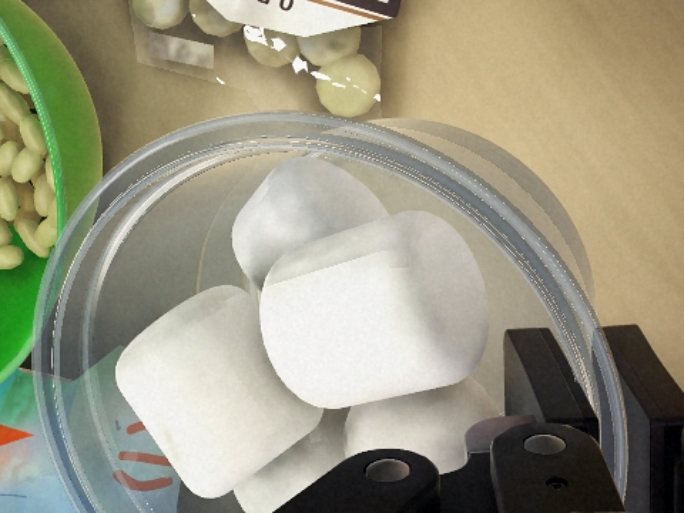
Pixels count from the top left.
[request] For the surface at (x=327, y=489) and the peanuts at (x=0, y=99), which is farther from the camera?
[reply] The peanuts at (x=0, y=99).
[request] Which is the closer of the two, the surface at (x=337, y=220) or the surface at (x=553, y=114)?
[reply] The surface at (x=337, y=220).
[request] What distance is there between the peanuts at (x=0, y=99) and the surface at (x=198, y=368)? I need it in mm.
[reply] 217 mm.
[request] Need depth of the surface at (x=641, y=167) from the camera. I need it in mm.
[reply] 298 mm.
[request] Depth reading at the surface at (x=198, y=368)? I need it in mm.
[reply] 165 mm.
